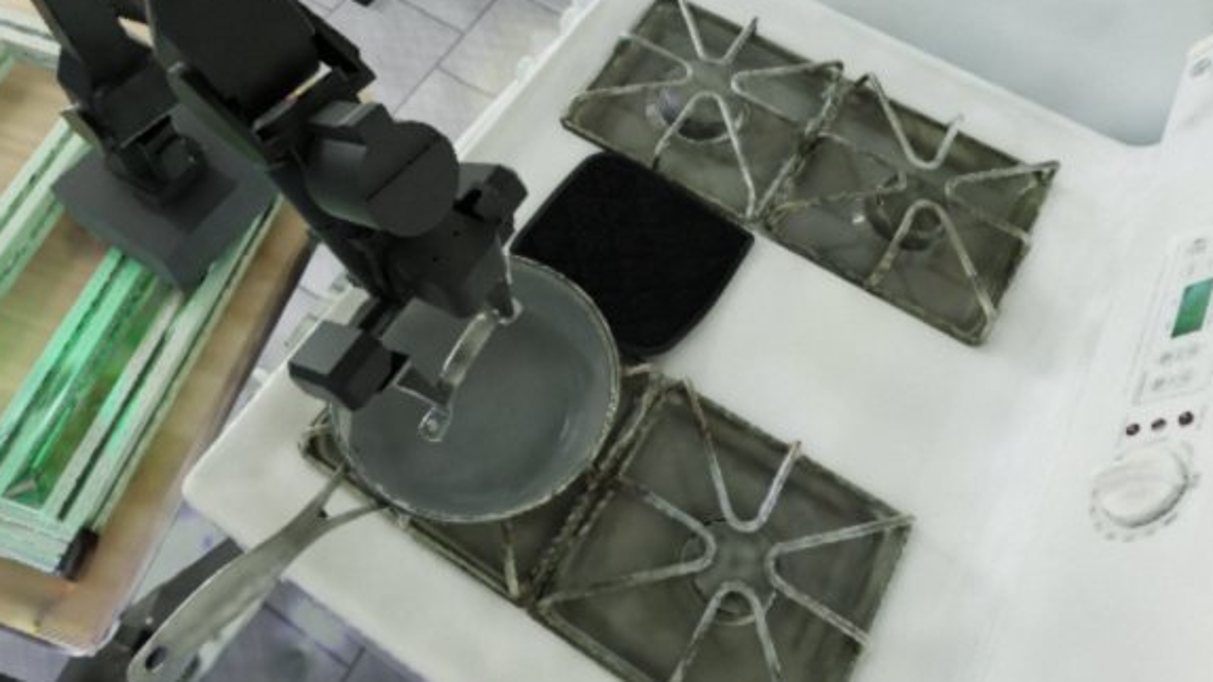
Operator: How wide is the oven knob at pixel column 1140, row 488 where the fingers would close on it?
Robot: Roughly 4.8 centimeters
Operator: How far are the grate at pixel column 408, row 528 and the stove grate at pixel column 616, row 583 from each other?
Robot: Roughly 16.0 centimeters
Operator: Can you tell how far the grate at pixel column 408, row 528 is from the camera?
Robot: Roughly 67.7 centimeters
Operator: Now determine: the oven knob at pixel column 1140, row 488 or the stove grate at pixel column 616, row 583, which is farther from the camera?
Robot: The stove grate
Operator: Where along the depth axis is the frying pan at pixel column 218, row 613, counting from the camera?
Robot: Roughly 54.0 centimeters
